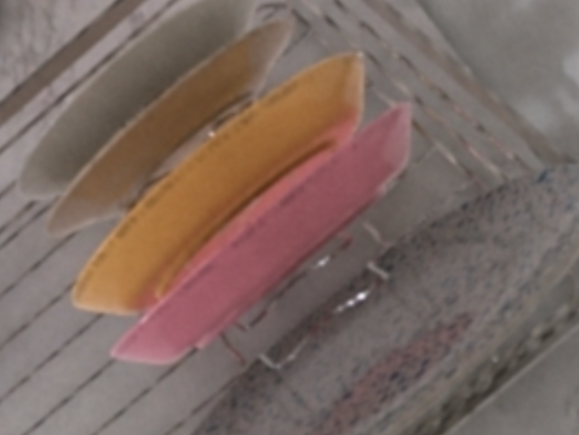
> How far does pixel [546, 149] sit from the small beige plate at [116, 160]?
207 mm.
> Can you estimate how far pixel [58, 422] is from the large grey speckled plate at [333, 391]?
240 mm.
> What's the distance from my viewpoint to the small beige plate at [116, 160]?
416 mm.
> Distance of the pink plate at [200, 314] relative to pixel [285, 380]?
113 mm.
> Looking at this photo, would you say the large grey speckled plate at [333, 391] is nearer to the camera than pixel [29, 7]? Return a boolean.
True
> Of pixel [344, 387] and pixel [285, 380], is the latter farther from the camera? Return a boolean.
True
